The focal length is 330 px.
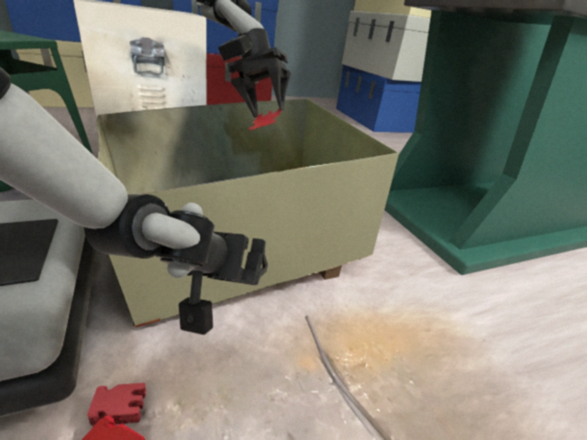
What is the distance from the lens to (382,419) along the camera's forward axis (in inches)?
25.21

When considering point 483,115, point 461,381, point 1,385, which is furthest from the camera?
point 483,115

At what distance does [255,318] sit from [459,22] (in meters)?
1.188

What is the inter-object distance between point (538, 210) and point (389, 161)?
0.745 metres

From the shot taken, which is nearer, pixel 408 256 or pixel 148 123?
pixel 148 123

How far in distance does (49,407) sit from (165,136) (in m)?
0.726

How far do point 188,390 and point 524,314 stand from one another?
914 millimetres

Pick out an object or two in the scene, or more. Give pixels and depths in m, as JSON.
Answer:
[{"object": "green plastic stool", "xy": [59, 82], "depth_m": 1.259}]

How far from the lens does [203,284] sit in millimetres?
745

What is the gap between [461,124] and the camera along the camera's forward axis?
1397 millimetres

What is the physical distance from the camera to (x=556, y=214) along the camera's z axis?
1226mm

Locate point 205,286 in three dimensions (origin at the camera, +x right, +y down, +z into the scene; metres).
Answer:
(-0.199, 0.151, 0.751)

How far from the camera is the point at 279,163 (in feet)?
4.055

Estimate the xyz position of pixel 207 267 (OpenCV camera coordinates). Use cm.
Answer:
(-11.4, 6.3, 44.1)

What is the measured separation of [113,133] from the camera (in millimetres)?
936

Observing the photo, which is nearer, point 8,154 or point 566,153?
point 8,154

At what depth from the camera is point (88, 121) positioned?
1.890 metres

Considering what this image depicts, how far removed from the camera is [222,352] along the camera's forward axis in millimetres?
723
